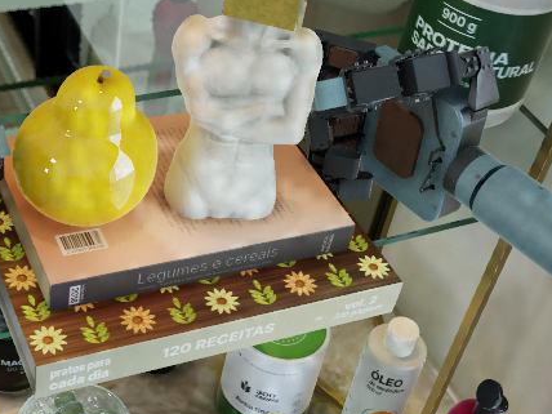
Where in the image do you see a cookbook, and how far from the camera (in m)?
[218,308], 0.693 m

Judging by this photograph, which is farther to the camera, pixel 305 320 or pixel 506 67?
pixel 506 67

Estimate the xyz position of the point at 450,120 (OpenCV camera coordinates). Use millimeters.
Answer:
(128, -64, 772)

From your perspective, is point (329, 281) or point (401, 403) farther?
point (401, 403)

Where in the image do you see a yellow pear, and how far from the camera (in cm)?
(103, 147), 64.7 cm

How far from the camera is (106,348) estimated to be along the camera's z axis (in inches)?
25.46

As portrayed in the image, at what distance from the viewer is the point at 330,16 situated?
1.007 m

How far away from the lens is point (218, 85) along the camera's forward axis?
2.125 feet

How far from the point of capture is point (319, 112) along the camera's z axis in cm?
84.5

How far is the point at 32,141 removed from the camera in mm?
652

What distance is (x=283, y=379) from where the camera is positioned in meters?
1.062

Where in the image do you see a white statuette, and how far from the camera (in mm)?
(258, 54), 647 mm

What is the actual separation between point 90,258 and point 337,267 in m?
0.183

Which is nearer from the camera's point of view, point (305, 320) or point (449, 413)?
point (305, 320)

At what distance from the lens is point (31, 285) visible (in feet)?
2.213

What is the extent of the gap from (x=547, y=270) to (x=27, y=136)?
369 millimetres

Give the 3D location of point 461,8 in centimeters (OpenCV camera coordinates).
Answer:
(15.6, -16.8, 89.0)

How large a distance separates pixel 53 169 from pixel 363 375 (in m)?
0.480

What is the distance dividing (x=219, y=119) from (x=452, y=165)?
212 mm

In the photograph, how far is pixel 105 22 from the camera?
883 millimetres
